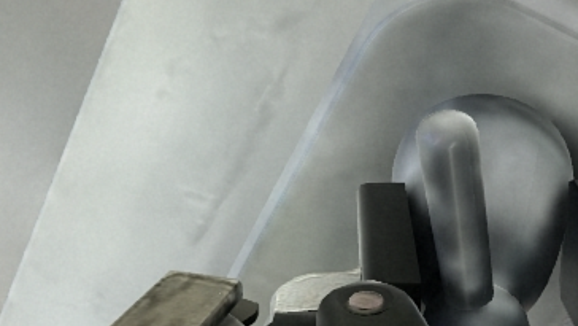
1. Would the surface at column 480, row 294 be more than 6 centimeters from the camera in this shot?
Yes
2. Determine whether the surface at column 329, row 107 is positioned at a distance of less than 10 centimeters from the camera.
No
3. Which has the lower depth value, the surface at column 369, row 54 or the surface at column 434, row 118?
The surface at column 434, row 118
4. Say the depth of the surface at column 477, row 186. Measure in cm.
13.2 centimeters
